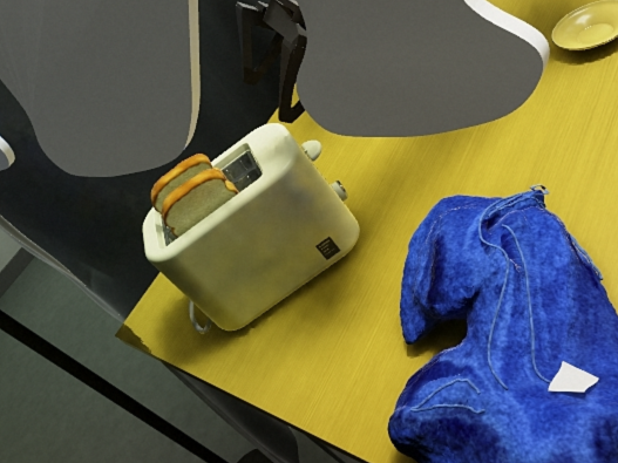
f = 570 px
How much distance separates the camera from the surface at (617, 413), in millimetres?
420 mm
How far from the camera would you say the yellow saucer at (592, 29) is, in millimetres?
745 mm
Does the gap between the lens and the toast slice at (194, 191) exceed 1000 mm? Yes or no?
no
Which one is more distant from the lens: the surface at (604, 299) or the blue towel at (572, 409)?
the surface at (604, 299)
